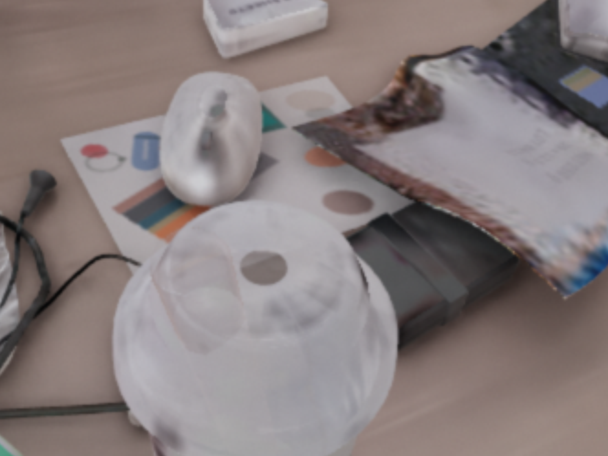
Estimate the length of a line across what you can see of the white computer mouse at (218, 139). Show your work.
Physical size ≈ 6.6 cm
Endpoints: (161, 139), (261, 139)
Apparent size = 261 - 161 = 100 px
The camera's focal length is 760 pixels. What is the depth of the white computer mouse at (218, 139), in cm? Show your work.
Depth = focal length × physical size / apparent size = 760 × 6.6 / 100 = 50.2 cm
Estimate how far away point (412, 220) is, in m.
0.51
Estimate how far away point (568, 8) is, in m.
0.70
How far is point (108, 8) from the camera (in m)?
0.62
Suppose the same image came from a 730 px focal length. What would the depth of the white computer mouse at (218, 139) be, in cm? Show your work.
Depth = focal length × physical size / apparent size = 730 × 6.6 / 100 = 48.2 cm
